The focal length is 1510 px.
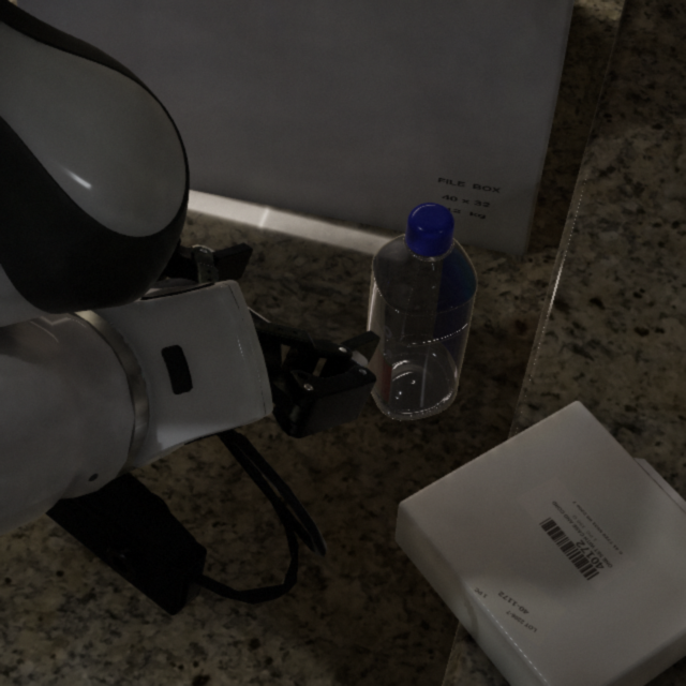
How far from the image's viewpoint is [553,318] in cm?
98.4

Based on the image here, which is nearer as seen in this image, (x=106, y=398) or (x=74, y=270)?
(x=74, y=270)

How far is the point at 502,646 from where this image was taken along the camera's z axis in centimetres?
80.7

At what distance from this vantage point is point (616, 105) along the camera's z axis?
111.2 centimetres

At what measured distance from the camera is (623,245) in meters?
1.026

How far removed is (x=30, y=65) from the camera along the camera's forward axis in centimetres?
53.5

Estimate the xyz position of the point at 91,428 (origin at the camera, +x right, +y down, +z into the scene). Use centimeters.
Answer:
(-10.6, 3.6, 63.9)

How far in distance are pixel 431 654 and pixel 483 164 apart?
35.8 cm

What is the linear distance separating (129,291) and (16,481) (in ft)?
0.305

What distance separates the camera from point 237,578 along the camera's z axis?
3.243ft

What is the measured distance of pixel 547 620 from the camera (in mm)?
803

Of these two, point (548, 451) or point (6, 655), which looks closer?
point (548, 451)

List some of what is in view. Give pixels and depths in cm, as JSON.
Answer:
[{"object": "bottle", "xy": [429, 314], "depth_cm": 97.5}]

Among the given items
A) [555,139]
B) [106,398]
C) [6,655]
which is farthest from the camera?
[555,139]

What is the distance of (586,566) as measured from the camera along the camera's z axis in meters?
0.823

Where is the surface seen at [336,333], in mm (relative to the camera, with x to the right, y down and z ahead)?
(-5, -7, 1117)

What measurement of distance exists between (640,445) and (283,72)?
0.365m

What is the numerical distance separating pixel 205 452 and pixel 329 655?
175 millimetres
